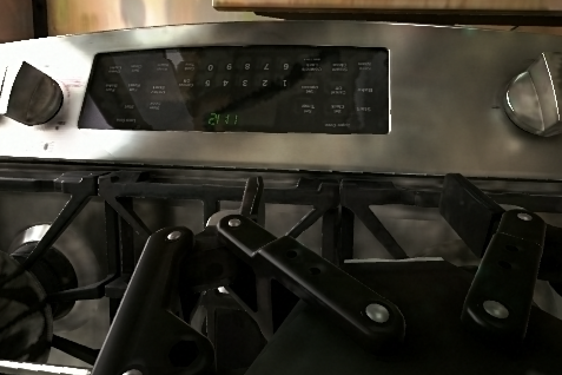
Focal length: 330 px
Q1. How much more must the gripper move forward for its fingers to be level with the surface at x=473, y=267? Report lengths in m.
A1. 0.09 m forward.

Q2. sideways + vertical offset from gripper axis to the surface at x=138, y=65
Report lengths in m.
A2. You'd move 0.18 m left and 0.04 m up.

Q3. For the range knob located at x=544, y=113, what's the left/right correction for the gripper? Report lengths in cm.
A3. My estimate is 16 cm right.

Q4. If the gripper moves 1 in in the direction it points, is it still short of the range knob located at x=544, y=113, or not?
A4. Yes.

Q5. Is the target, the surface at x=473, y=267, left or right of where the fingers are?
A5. Should be right.

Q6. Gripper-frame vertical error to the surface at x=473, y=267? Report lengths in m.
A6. The gripper should go 0.13 m down.

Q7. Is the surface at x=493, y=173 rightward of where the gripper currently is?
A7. Yes.

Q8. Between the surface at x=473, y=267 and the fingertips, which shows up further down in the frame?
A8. The surface at x=473, y=267 is further down in the frame.

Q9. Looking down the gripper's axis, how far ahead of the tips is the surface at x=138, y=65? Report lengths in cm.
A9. About 19 cm along the axis.

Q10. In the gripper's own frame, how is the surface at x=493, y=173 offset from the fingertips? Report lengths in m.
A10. You'd move 0.13 m right, 0.03 m down and 0.07 m forward.

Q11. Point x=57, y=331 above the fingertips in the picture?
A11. No.

